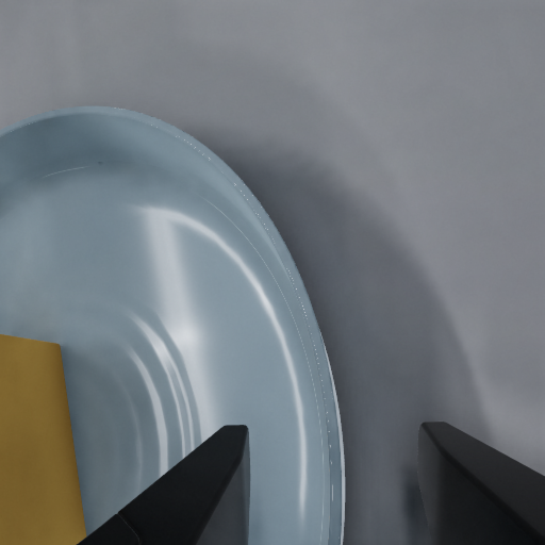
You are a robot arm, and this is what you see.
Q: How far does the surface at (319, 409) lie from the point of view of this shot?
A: 5 inches.
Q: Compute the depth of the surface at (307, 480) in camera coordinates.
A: 5 inches.
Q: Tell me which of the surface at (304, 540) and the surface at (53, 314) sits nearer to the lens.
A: The surface at (304, 540).
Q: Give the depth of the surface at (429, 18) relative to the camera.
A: 6 inches.
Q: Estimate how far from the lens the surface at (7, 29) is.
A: 9 inches.
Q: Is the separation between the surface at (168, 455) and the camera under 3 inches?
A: No.
